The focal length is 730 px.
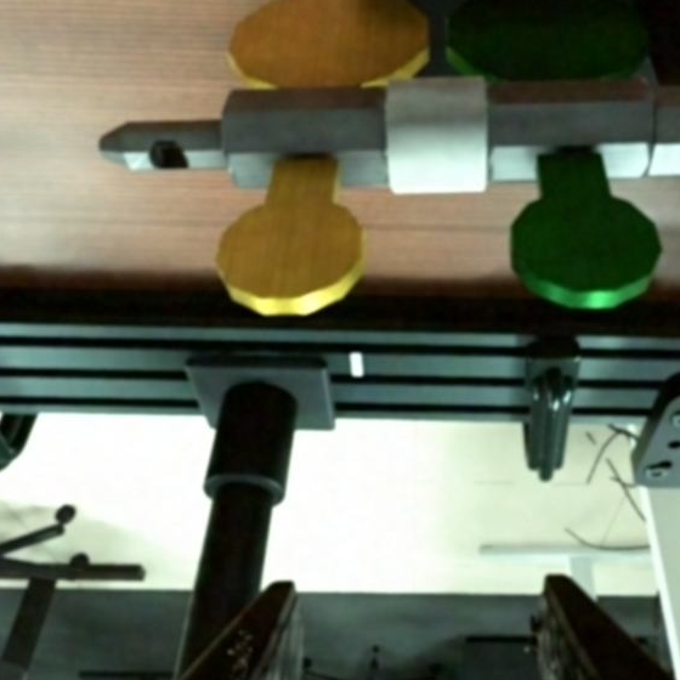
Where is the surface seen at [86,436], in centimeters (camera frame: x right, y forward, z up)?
(-62.6, 196.1, -24.2)

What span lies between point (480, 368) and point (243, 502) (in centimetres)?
10.1

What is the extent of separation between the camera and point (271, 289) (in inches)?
4.58

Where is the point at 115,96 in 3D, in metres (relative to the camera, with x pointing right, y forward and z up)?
(-0.065, 0.225, 0.072)

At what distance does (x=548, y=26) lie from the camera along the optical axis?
0.157 m

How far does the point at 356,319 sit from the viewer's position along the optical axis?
28.4 centimetres

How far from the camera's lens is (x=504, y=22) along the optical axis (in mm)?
160

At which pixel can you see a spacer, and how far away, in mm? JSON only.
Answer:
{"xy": [442, 109], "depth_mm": 129}

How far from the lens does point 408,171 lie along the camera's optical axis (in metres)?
0.134

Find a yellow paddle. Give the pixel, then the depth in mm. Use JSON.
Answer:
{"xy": [315, 137], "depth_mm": 134}

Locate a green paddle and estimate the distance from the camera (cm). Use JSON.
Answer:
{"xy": [560, 86], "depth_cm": 13.0}

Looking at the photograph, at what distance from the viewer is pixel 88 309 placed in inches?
11.64

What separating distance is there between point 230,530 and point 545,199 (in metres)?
0.183

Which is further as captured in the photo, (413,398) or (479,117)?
(413,398)

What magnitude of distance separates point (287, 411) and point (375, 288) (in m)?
0.060

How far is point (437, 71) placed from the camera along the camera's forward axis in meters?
0.197

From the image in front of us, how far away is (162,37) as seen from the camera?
208 mm

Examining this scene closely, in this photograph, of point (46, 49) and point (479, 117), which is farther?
point (46, 49)

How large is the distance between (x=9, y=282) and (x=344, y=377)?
0.131 m
